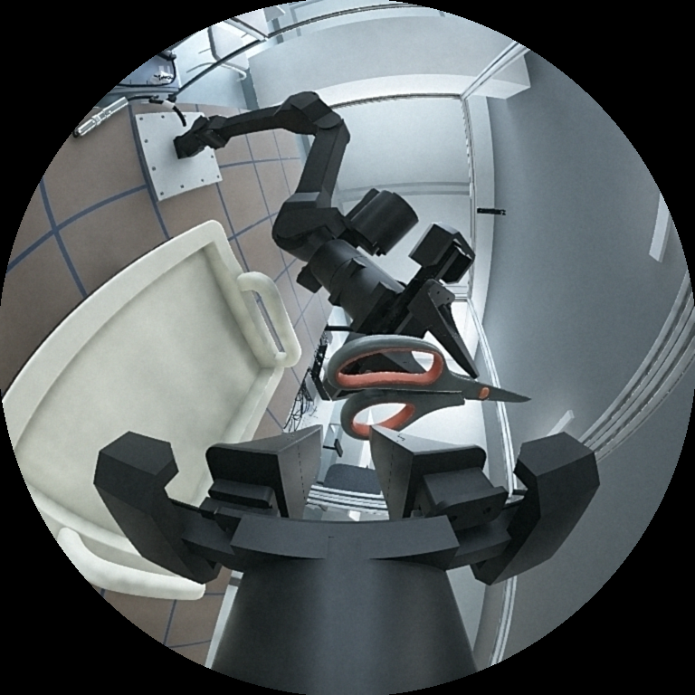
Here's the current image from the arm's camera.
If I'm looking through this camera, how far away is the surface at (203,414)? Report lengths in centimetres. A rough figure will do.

I'd say 24 centimetres.

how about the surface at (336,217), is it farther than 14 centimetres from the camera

Yes

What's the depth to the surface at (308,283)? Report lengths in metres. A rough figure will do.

It's roughly 0.28 metres from the lens.

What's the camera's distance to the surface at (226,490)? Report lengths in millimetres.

Looks like 66 millimetres.

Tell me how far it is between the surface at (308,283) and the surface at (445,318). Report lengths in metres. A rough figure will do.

I get 0.16 metres.

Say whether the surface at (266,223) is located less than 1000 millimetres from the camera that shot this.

Yes

